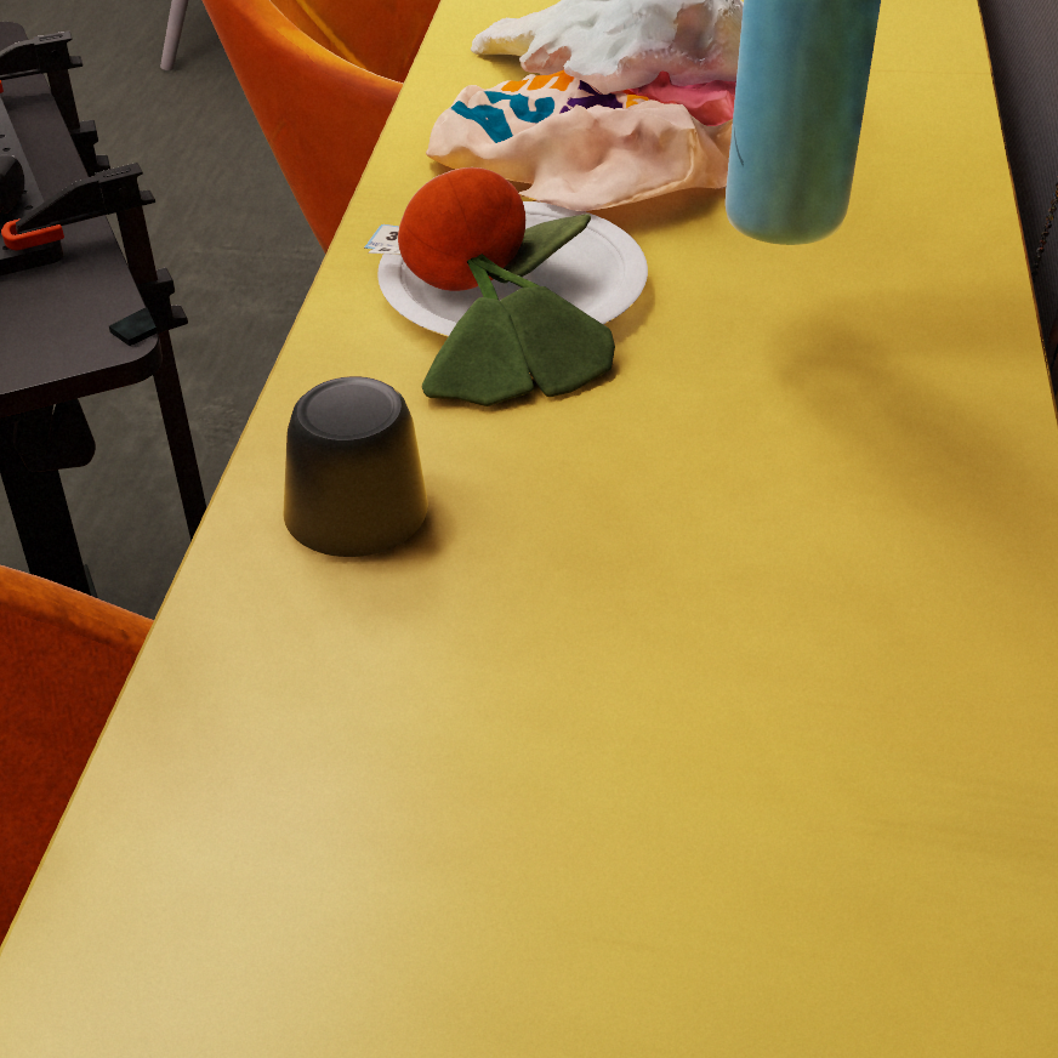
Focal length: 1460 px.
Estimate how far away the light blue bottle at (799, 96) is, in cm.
76.4
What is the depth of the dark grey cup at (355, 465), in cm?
77.9
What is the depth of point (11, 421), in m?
0.969
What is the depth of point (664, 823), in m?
0.631
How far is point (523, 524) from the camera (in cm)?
78.3
